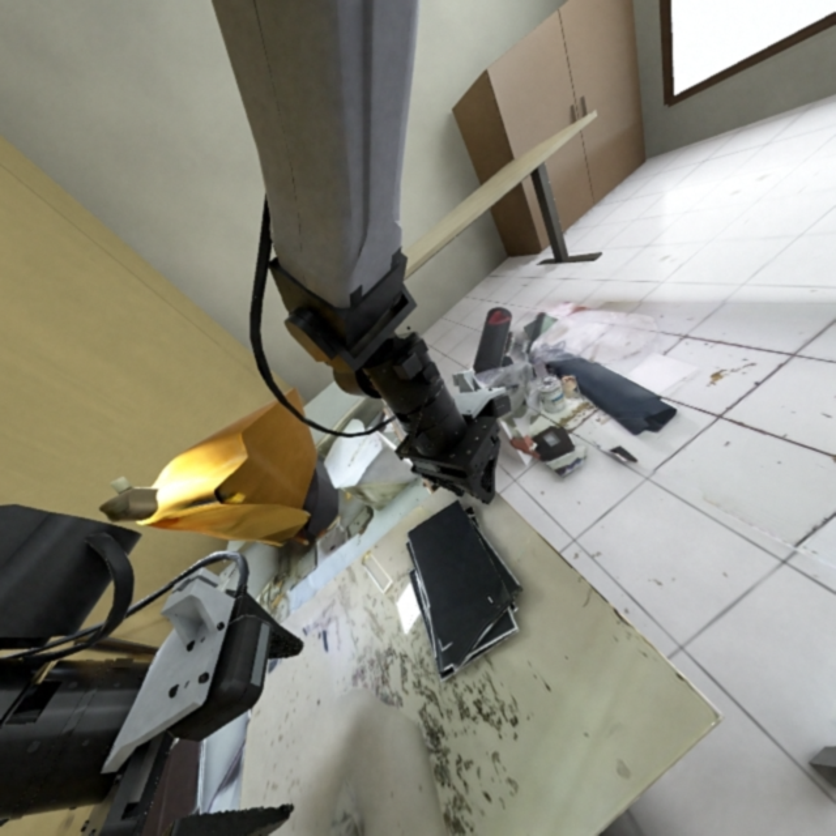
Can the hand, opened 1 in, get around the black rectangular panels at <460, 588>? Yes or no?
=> No.
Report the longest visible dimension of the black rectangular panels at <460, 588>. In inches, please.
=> 4.6 in.
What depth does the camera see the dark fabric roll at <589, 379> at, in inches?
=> 46.5 in.
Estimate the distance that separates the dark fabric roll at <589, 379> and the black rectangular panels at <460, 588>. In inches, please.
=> 47.2 in.
